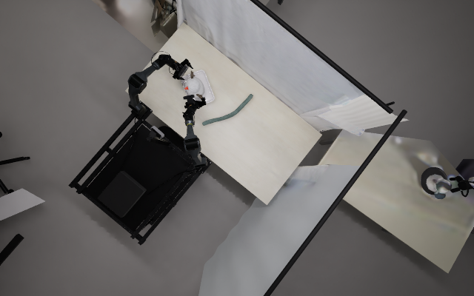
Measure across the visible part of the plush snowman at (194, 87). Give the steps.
Physical size ≈ 16.4 cm
Edges: (187, 79), (202, 95)
Size in the image = √((202 - 187)² + (95 - 79)²) = 22 px
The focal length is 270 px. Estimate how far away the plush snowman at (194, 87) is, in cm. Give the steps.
Depth = focal length × physical size / size in the image = 270 × 16.4 / 22 = 201.3 cm
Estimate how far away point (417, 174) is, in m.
2.206
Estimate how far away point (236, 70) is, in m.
2.171
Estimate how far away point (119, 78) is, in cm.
286.2
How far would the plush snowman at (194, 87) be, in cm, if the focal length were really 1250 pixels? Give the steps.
Depth = focal length × physical size / size in the image = 1250 × 16.4 / 22 = 931.8 cm
